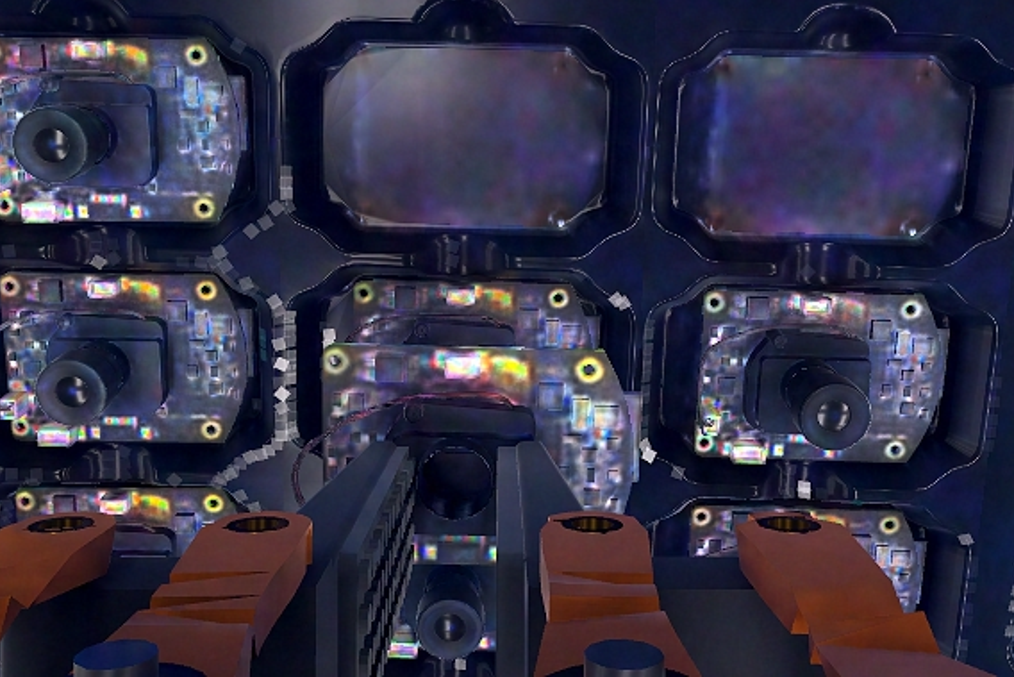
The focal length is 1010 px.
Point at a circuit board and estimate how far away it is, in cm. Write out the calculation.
Position in the image: (747, 406)
Edges: (698, 375), (943, 381)
Size in the image = sqrt((943 - 698)**2 + (381 - 375)**2) = 245 px
True size ~ 5.5 cm
Depth = focal length * true size / size in the image = 1010 * 5.5 / 245 = 22.7 cm
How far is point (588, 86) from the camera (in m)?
0.219
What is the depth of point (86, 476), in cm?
23.1
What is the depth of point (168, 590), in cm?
7.9
